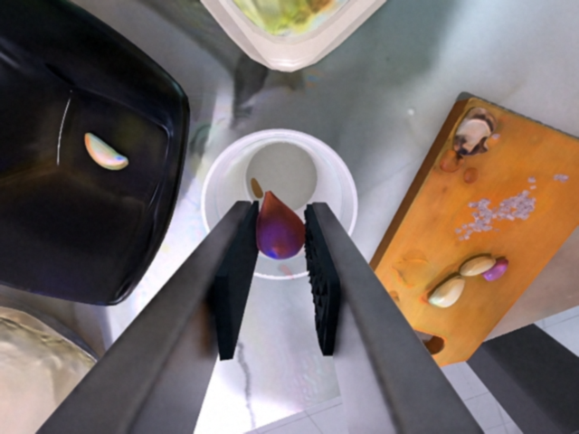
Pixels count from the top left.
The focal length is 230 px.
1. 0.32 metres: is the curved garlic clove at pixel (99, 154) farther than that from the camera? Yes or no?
no
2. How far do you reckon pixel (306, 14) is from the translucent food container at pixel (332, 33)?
about 0.034 metres
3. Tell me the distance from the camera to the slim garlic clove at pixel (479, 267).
about 0.182 metres
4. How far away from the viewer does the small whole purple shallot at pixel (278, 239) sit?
about 0.082 metres
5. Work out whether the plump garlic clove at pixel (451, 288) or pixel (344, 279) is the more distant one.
the plump garlic clove at pixel (451, 288)
